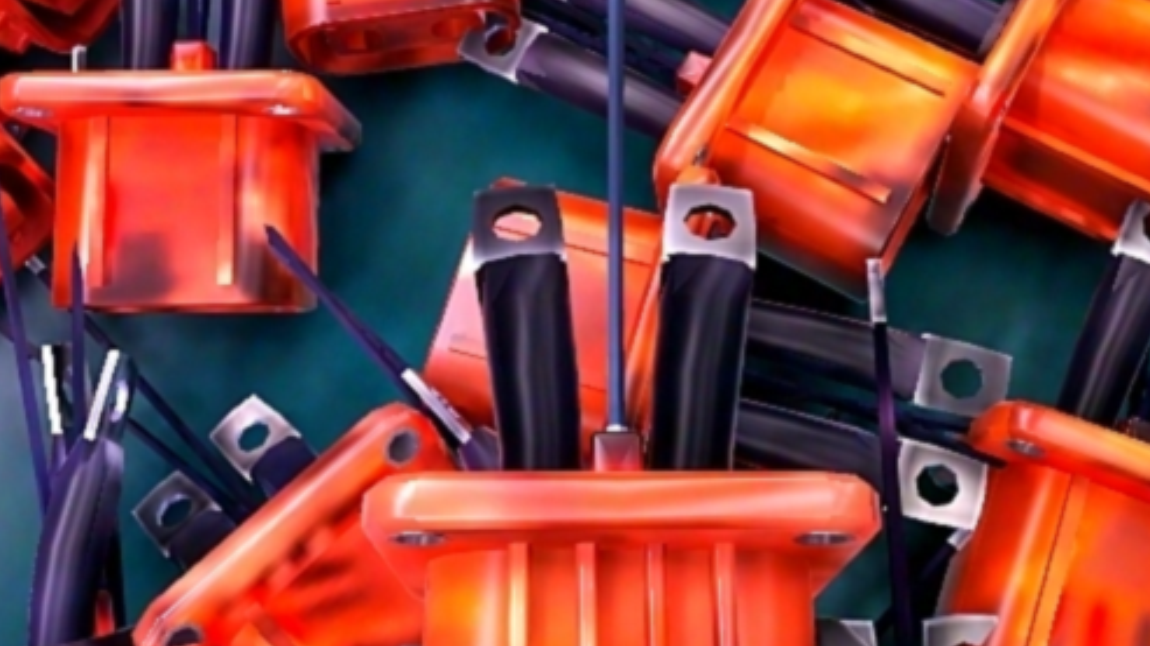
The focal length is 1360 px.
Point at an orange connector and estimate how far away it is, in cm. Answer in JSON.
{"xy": [651, 612], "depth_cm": 10.2}
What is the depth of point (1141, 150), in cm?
16.1
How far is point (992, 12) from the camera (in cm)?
17.4
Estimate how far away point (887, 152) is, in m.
0.16
